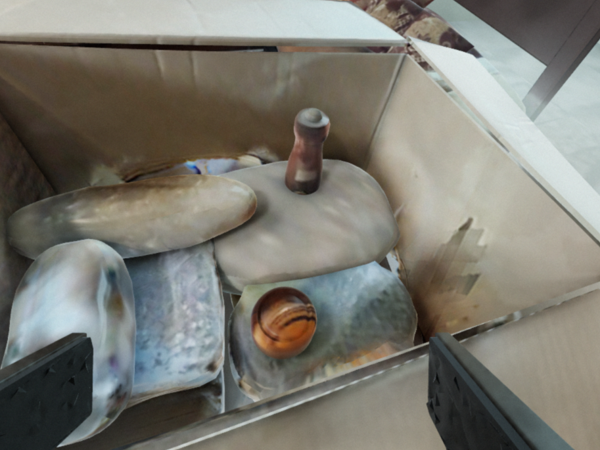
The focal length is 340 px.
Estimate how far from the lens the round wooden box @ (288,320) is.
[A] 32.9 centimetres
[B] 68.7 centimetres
[A] 32.9 centimetres

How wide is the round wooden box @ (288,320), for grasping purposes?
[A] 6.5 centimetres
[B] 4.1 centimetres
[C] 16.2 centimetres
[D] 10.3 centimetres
[A] 6.5 centimetres

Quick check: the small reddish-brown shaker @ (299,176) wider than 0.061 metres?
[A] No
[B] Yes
[A] No

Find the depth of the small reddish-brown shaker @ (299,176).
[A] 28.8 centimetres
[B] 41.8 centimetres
[B] 41.8 centimetres

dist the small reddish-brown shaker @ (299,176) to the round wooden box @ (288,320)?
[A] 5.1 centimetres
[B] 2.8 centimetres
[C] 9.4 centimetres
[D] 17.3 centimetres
[D] 17.3 centimetres

